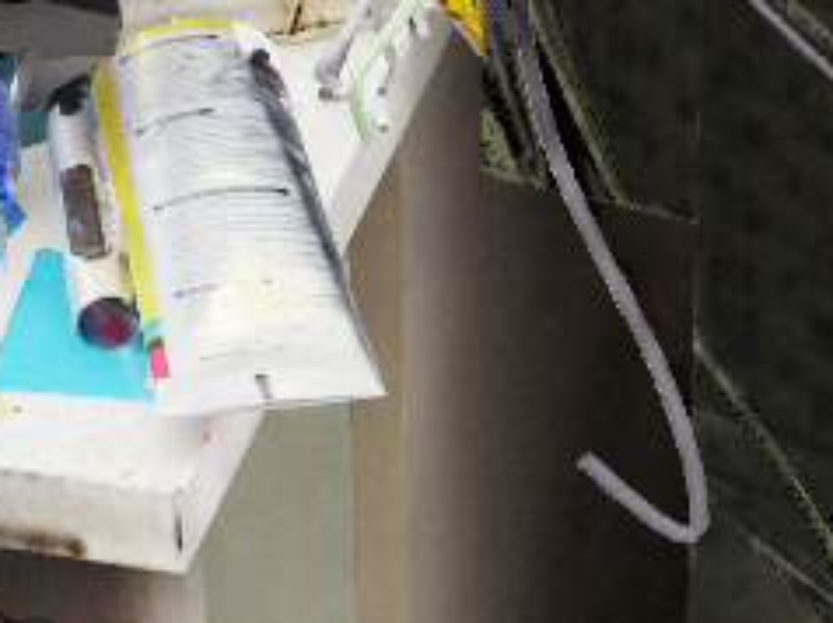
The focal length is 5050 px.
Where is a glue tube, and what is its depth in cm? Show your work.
Position in the image: (222, 246)
Opposite edges: (126, 240), (321, 199)
Size in pixels = √((321 - 126)² + (240 - 199)²) = 199 px
Physical size ≈ 5.0 cm
Depth = focal length × physical size / size in pixels = 5050 × 5.0 / 199 = 126.9 cm
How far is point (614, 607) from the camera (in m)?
1.804
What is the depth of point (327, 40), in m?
1.379
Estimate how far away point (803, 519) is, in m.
1.397
